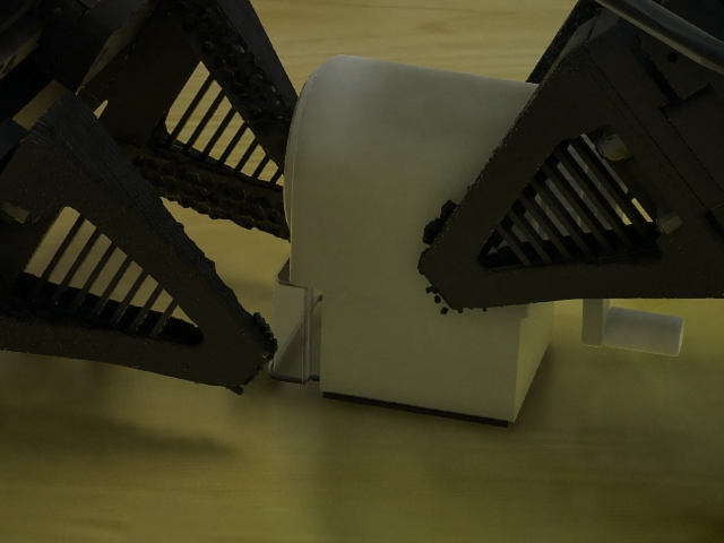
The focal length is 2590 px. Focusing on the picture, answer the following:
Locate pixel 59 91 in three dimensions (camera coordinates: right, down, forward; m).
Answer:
(-0.076, -0.045, 0.652)

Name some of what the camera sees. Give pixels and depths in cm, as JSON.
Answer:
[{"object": "white pencil sharpener", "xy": [364, 239], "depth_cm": 61.5}]

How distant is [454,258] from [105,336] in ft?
0.274

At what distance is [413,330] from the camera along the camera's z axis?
24.54 inches

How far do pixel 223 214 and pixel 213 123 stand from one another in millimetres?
108

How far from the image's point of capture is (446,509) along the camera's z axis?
0.594 metres

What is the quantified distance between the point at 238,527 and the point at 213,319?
0.050 m

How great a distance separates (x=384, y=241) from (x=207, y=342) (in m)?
0.049

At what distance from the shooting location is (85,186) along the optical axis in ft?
1.904

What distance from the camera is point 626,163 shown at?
0.575m

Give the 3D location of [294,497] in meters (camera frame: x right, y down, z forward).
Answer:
(-0.016, 0.052, 0.597)

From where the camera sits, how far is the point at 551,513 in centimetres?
59.4

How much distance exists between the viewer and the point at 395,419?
63.0cm

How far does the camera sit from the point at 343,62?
2.048ft

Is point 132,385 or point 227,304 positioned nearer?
point 227,304

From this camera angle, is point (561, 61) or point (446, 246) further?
point (446, 246)

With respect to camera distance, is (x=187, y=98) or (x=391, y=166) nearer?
(x=391, y=166)

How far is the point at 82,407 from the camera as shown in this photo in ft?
2.071
